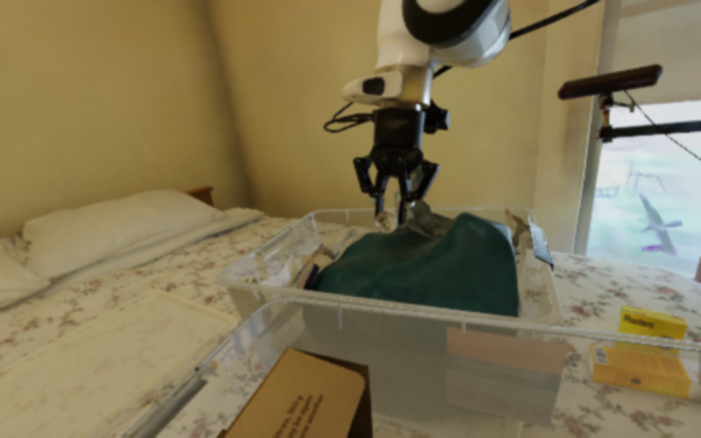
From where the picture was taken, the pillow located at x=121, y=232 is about 122 cm away.
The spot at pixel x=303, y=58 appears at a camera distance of 161 cm.
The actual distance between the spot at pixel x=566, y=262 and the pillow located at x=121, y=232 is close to 153 cm.
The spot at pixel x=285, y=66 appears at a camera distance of 170 cm.
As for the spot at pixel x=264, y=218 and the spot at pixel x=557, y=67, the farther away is the spot at pixel x=264, y=218.
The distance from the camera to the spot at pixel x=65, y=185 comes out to 146 cm.
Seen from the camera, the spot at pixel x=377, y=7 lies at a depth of 129 cm.
